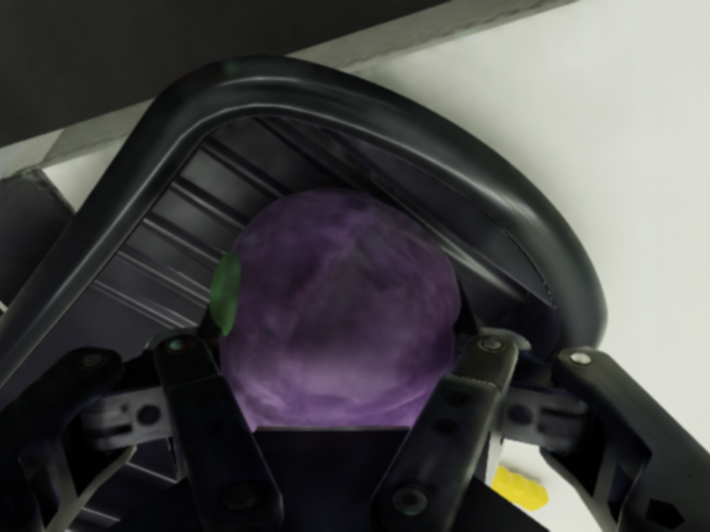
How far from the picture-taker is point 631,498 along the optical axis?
9.8cm

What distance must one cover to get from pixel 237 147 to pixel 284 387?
0.070 m

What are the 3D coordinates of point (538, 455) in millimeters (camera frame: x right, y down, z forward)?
(85, 88, 287)

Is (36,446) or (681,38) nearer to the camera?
(36,446)

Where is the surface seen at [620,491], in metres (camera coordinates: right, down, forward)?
(0.052, 0.044, 0.121)

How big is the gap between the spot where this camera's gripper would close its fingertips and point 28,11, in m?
0.955

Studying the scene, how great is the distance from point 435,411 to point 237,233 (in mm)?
104

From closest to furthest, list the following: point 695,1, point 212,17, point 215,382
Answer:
point 215,382 → point 695,1 → point 212,17

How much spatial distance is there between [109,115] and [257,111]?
8.4cm

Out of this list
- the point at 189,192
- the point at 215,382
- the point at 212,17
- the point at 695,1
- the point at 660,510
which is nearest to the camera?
the point at 660,510

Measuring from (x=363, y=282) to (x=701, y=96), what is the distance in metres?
0.108

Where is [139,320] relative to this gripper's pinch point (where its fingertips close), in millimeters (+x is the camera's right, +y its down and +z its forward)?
(-73, 9, 30)

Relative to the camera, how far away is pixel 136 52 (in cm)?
95.9

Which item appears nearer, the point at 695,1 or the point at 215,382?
the point at 215,382

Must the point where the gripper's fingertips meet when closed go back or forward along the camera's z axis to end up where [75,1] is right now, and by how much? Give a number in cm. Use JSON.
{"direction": "forward", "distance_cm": 71.5}

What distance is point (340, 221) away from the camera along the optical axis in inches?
5.66

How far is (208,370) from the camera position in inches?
5.17

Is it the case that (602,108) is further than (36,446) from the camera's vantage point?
Yes

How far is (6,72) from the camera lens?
0.979 metres

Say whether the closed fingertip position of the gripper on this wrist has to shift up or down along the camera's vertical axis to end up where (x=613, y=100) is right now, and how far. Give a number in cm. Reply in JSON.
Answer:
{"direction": "up", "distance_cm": 5.6}

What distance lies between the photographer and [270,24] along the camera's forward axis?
0.930m

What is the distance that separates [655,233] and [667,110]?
0.045 meters

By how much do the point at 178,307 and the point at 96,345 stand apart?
0.041 m

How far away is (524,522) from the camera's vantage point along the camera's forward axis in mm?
97

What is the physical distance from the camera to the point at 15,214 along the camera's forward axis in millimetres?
192

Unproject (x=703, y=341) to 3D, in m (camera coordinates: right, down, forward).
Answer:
(0.132, 0.029, 0.233)

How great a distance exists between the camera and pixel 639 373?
0.247m
